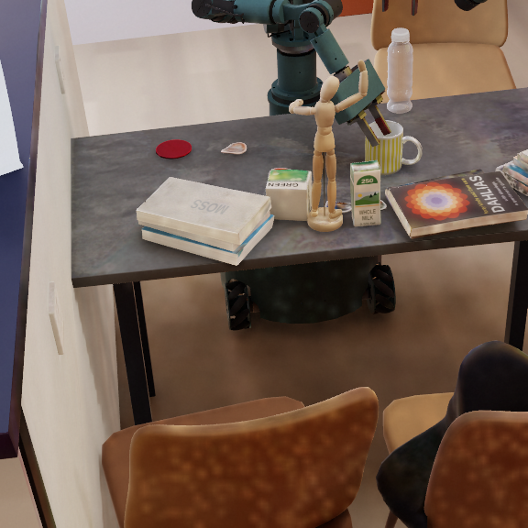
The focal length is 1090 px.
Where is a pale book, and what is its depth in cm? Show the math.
Pixel: (228, 210)
Edge pixels: (147, 199), (259, 221)
Span in the image = √((259 - 147)² + (221 - 199)²) = 114 px
True span ≈ 23.6 cm
Depth = focal length · true span / span in the image = 1090 · 23.6 / 114 = 225.6 cm
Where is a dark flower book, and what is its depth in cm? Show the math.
Pixel: (428, 216)
Edge pixels: (397, 212), (517, 194)
Span in the image = √((517 - 397)² + (212 - 194)²) = 121 px
True span ≈ 24.0 cm
Depth = focal length · true span / span in the image = 1090 · 24.0 / 121 = 216.2 cm
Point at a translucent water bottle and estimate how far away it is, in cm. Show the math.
Pixel: (401, 82)
Edge pixels: (399, 113), (400, 42)
Span in the image = √((400 - 399)² + (113 - 42)²) = 71 px
True span ≈ 17.2 cm
Depth = focal length · true span / span in the image = 1090 · 17.2 / 71 = 264.1 cm
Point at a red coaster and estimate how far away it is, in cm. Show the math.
Pixel: (175, 146)
Edge pixels: (155, 149), (191, 149)
Span in the image = 191 - 155 = 36 px
True span ≈ 8.4 cm
Depth = focal length · true span / span in the image = 1090 · 8.4 / 36 = 254.3 cm
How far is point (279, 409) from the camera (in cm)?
220.7
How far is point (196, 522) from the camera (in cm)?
181.1
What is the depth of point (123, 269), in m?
2.15
